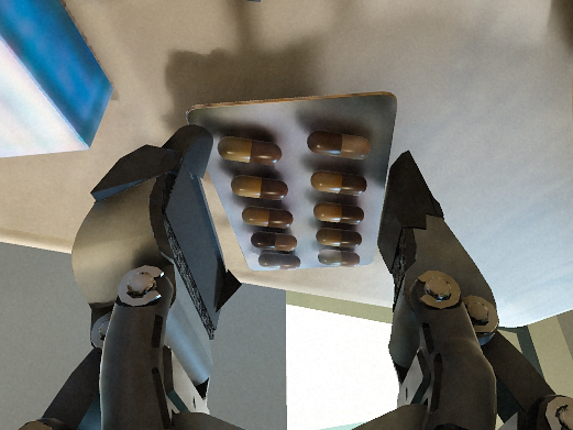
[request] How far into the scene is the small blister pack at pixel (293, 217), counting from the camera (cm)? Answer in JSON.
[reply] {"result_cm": 14.8}
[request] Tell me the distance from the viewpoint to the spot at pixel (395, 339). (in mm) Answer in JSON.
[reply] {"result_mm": 99}
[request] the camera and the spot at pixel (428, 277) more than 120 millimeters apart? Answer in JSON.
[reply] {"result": false}
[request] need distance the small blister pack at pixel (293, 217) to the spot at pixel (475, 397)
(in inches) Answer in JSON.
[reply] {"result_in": 3.7}
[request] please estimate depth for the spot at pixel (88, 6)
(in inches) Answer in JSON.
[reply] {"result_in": 4.4}
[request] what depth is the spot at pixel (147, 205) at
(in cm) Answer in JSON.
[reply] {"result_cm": 8.5}
